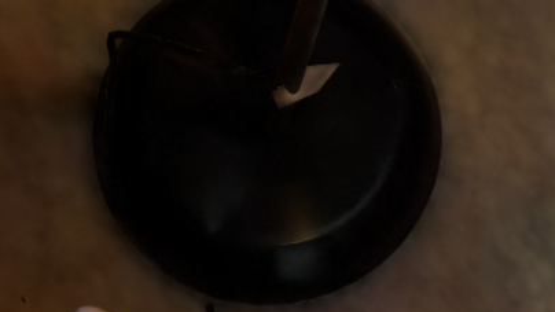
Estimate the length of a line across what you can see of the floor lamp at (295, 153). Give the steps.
Actual span ~ 22.7 cm
Endpoints: (93, 153), (440, 153)
Span in pixels = 440 - 93 = 347 px
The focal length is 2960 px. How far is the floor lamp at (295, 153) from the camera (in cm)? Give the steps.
Distance from the camera = focal length * actual span / span in pixels = 2960 * 22.7 / 347 = 193.6 cm
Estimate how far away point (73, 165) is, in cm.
195.6
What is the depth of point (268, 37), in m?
1.924
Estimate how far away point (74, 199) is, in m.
1.952
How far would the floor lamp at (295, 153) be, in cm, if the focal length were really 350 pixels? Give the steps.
Distance from the camera = focal length * actual span / span in pixels = 350 * 22.7 / 347 = 22.9 cm
